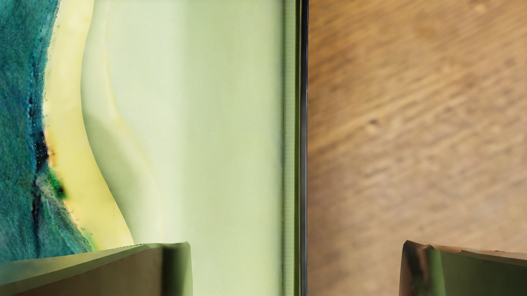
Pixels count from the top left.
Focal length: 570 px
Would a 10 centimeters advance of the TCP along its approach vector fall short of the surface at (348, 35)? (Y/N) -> N.
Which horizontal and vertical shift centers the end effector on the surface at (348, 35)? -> 2.0 centimeters to the right, 3.8 centimeters up.
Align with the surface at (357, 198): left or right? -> Right.
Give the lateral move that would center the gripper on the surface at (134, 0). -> 4.5 centimeters to the left.
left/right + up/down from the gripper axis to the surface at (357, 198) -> 2.3 centimeters to the right, 1.1 centimeters down.
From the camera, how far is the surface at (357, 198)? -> ~17.9 centimeters.
